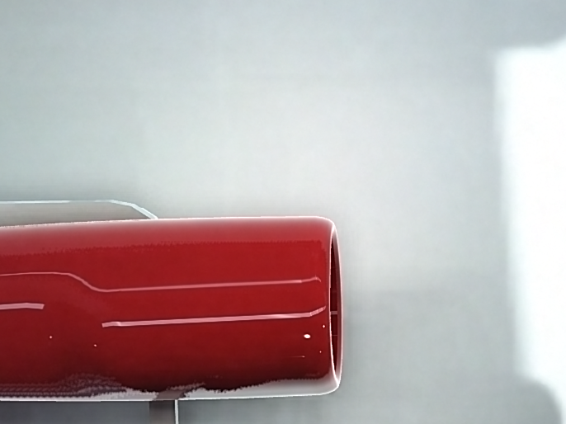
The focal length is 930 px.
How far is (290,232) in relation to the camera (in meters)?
0.075

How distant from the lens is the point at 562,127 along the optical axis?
0.109m

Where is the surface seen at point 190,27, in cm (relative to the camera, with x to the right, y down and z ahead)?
(-1.1, -2.1, 10.9)

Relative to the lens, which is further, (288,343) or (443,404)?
(443,404)

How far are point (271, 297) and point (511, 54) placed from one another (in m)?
0.052

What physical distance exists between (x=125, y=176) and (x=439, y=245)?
3.8 cm

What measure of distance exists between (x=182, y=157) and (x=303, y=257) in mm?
41

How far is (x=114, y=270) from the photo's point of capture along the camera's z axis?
74 mm

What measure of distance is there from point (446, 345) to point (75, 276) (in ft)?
0.177

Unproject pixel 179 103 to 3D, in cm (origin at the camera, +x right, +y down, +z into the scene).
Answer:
(-1.2, -1.3, 11.0)

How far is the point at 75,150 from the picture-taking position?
0.111m

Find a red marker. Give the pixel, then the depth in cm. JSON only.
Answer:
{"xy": [71, 338], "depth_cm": 7.3}

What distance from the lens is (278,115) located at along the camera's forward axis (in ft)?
0.359

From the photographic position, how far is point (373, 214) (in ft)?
0.363

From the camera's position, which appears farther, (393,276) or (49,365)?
(393,276)

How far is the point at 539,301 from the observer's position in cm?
11.1

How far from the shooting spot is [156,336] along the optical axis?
0.235 feet
